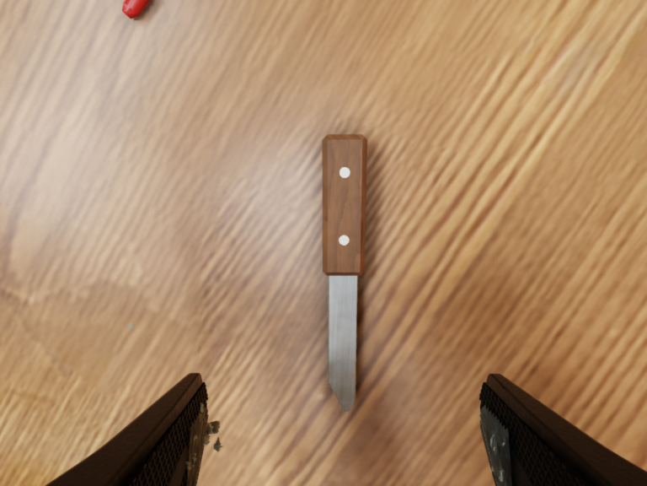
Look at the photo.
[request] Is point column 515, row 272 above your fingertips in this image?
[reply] Yes
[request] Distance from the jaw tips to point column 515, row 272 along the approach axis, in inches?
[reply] Approximately 2.6 inches
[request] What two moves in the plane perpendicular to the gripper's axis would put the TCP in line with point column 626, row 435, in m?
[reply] Right: 0.131 metres, then down: 0.074 metres
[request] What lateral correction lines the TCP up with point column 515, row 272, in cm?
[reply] Right: 7.6 centimetres
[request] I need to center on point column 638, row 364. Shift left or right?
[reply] Right
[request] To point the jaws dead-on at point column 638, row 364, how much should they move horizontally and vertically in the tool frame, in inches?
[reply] Right: 5.2 inches, then down: 1.6 inches
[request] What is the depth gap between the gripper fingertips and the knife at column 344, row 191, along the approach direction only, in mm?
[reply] Approximately 64 millimetres
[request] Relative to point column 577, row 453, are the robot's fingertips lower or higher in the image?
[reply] Higher
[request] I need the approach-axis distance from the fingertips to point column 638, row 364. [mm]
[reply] Approximately 52 millimetres
